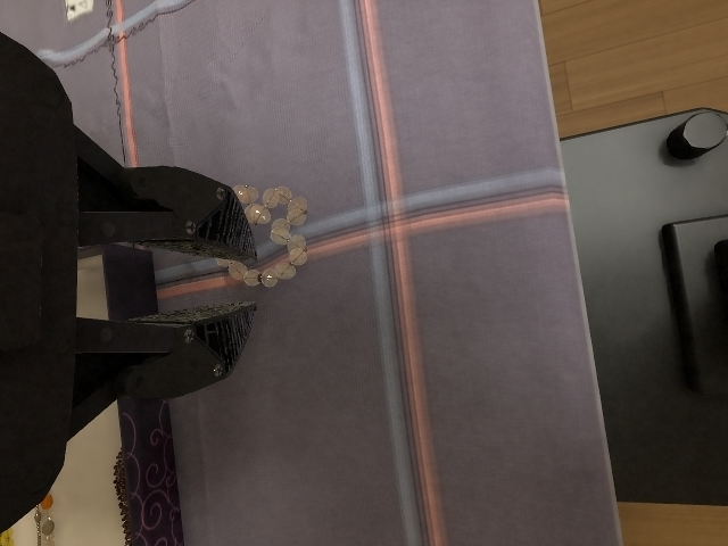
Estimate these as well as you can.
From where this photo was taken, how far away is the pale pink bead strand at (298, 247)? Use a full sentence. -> The range from the camera to the pale pink bead strand at (298, 247) is 20.2 cm.
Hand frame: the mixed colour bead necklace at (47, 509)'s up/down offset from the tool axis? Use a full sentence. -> Looking through the wrist camera, the vertical separation between the gripper's forward line and the mixed colour bead necklace at (47, 509) is 15.9 cm down.
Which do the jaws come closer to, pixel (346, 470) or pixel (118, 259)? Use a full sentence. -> From the fingertips, the nearer of pixel (346, 470) and pixel (118, 259) is pixel (118, 259).
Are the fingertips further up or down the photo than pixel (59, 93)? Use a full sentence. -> The fingertips are further down in the photo.
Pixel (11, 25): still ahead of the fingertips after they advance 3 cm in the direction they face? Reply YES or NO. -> YES
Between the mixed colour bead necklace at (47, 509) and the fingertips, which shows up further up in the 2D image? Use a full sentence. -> In the 2D image, the fingertips appear further up.
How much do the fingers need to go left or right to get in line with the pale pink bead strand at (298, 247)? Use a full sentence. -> The horizontal offset in the image from the tool tip to the pale pink bead strand at (298, 247) is 2.6 cm to the right.
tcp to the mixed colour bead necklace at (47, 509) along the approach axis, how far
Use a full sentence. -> Ignoring sideways offset, the mixed colour bead necklace at (47, 509) is ahead of the fingertips along the tool axis by 3.7 cm.
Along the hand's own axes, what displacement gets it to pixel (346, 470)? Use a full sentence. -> Using the gripper's own axes, the move from the fingertips to pixel (346, 470) is 5.1 cm to the right, 10.2 cm down and 1.1 cm forward.
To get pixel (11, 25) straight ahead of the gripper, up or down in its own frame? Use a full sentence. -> To aim directly at pixel (11, 25), the end effector must shift, in its own frame, up.
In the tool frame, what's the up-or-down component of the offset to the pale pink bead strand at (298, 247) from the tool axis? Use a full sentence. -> The gripper's vertical error to the pale pink bead strand at (298, 247), expressed in its own frame, is 1.9 cm up.
